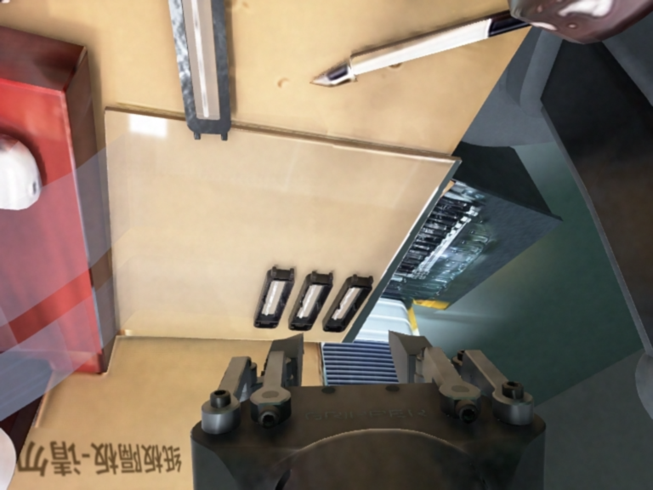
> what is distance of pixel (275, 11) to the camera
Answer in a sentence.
Pixel (275, 11) sits about 0.269 m away.
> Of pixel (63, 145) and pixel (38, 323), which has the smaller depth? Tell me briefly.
Looks like pixel (63, 145).
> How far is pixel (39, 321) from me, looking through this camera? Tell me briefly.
Close to 0.424 m.
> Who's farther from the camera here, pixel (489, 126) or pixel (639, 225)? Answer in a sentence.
It would be pixel (489, 126).
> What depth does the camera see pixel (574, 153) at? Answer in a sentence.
Its depth is about 0.689 m.
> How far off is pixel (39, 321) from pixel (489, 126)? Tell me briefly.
Estimated: 0.897 m.
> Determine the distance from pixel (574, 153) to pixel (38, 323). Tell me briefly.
0.771 m or so.
